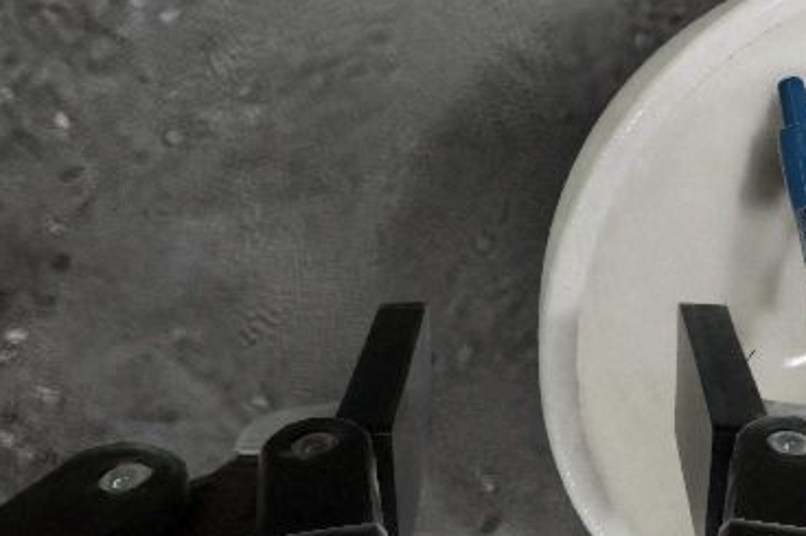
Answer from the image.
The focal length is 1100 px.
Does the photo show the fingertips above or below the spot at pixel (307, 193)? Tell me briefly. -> In the photo, the fingertips are below the spot at pixel (307, 193).
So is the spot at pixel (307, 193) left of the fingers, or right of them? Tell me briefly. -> Left, no doubt.
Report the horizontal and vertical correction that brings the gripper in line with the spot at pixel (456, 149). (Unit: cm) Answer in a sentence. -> Adjust 2.0 centimeters to the left and 1.3 centimeters up.
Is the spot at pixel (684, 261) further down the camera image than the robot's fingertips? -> No.
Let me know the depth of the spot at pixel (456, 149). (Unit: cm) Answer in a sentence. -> It's roughly 23.0 centimeters from the lens.
